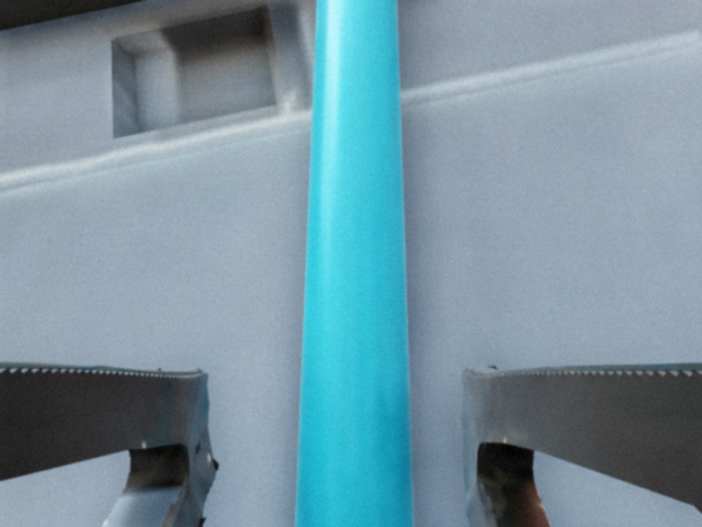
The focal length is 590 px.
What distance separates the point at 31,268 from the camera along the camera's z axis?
0.432 feet

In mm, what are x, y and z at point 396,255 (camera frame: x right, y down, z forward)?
(7, -1, 92)

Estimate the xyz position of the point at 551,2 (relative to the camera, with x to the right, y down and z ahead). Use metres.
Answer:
(0.056, -0.073, 0.166)

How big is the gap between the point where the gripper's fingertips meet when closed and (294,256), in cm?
4.8

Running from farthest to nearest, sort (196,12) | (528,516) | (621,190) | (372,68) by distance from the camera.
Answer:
1. (196,12)
2. (621,190)
3. (372,68)
4. (528,516)

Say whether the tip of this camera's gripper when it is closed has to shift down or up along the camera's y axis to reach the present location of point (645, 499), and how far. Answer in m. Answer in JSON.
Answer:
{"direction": "down", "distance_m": 0.019}

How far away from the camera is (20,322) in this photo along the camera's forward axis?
0.126 m

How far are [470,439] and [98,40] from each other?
0.157 metres

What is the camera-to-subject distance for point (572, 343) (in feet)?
0.379

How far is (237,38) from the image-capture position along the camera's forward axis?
0.589 ft

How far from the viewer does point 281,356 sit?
11.9cm

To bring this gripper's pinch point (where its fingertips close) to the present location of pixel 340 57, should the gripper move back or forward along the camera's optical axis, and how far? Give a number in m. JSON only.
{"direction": "forward", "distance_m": 0.017}

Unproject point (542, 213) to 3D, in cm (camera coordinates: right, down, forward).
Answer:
(4.1, -1.1, 12.8)

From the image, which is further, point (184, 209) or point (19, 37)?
point (19, 37)

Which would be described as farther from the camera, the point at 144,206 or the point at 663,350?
the point at 144,206

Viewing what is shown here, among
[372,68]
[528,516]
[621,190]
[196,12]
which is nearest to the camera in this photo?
[528,516]

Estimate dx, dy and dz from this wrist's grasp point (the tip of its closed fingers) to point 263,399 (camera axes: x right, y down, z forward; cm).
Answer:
(-1.5, 0.4, 2.8)

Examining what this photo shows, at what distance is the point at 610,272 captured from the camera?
0.397ft

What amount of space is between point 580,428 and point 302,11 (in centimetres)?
15.6

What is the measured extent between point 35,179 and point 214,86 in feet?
0.180

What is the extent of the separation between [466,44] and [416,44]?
0.014m

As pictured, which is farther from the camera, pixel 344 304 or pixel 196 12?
pixel 196 12

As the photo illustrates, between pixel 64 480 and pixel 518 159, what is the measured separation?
0.374 feet

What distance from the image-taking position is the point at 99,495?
11.0 cm

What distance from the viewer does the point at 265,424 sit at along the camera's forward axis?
4.47 inches

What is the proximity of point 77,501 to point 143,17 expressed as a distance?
134mm

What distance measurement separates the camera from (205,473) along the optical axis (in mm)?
81
